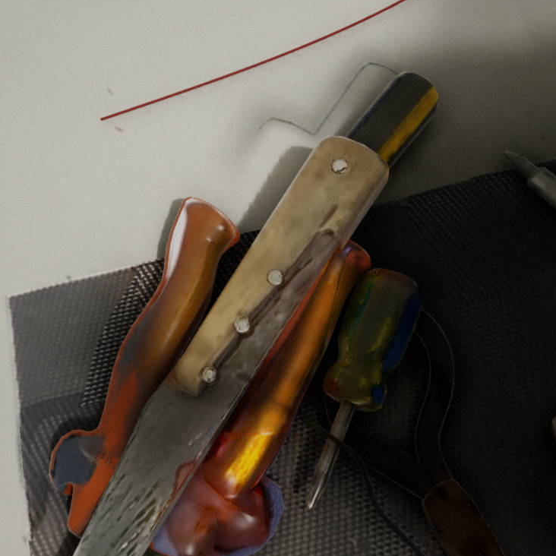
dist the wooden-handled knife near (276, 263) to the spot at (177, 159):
0.083 m
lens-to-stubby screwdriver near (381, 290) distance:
0.237 m
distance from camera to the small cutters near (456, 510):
0.224 m
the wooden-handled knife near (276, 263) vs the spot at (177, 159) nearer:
The wooden-handled knife near (276, 263)
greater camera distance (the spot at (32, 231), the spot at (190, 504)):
The spot at (32, 231)
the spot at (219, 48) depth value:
0.323 m
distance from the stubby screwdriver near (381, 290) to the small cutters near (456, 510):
0.069 m
